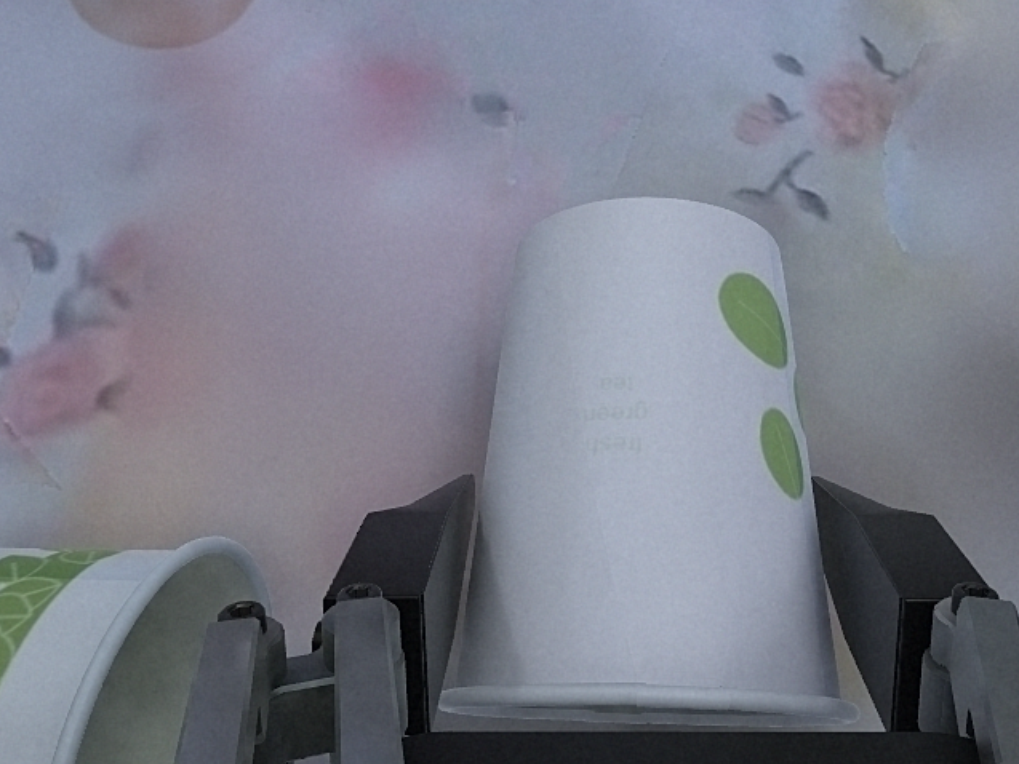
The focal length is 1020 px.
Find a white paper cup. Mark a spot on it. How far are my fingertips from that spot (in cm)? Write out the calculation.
Where the fingertips would meet: at (640, 487), depth ≈ 19.1 cm
White paper cup: at (698, 614), depth ≈ 14.0 cm
Ahead = object depth - fingertip depth = 14.0 - 19.1 = -5.1 cm
Right of the fingertips ≈ 0.6 cm
Down from the fingertips ≈ 0.9 cm
Total distance = sqrt(ahead^2 + right^2 + down^2) = sqrt((-5.1)^2 + 0.6^2 + 0.9^2) = 5.2 cm
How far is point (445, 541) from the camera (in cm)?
14.9
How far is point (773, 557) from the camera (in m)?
0.150
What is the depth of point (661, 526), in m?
0.146
